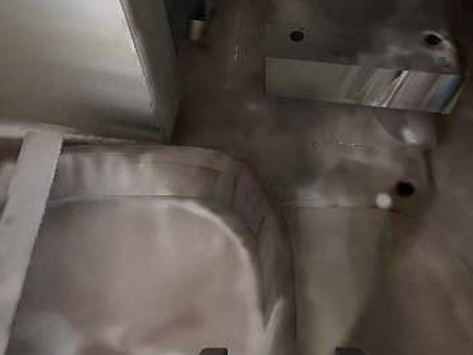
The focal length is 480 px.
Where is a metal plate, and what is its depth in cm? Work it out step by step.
Location: (340, 19)
Opposite edges: (268, 10), (463, 30)
Apparent span = sqrt((463 - 268)^2 + (30 - 10)^2) = 196 px
Physical span ≈ 11.3 cm
Distance from the camera = focal length * physical span / apparent span = 480 * 11.3 / 196 = 27.7 cm
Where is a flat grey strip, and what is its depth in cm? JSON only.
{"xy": [0, 297], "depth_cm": 17.7}
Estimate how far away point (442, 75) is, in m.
0.260
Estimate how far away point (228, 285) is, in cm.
20.9
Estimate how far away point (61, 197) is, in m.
0.230
